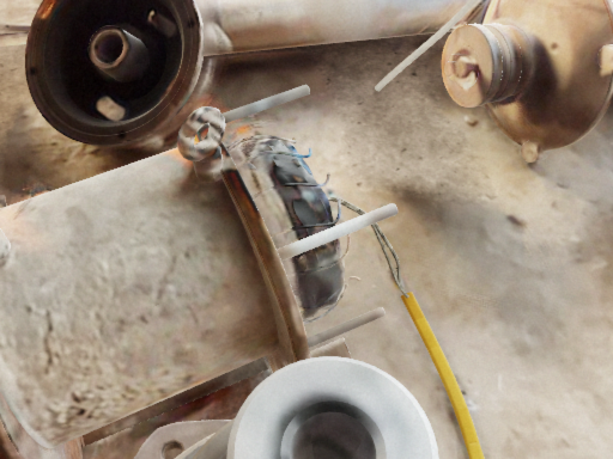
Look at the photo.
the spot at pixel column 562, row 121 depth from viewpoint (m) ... 0.848
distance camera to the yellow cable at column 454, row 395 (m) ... 0.720
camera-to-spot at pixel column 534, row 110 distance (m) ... 0.861
